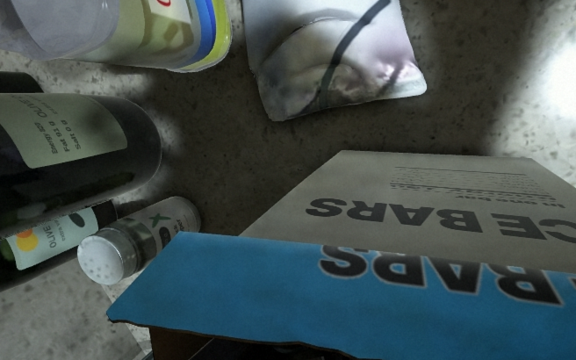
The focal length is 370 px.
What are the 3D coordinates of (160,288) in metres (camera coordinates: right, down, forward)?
(-0.022, 0.019, 0.064)

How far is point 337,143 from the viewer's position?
1.017 feet

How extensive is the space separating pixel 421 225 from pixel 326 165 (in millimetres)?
114

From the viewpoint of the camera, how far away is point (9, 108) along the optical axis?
251mm

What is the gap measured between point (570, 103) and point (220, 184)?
0.286 m

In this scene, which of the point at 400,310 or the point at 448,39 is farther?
the point at 448,39

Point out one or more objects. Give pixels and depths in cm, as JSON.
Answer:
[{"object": "ice bar box", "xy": [570, 314], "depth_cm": 5.1}]

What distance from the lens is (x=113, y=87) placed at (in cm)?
36.7

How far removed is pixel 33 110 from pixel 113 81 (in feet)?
0.367

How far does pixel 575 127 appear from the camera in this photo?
0.252m

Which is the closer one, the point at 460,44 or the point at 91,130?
the point at 460,44

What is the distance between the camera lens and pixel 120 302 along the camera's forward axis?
6.2 centimetres

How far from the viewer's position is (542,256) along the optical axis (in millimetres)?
107

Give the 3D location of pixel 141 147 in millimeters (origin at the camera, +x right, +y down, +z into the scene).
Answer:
(-124, -26, 334)

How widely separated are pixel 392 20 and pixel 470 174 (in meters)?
0.123

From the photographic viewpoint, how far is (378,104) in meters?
0.292

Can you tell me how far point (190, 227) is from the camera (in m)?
0.350

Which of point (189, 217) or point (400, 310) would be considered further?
point (189, 217)
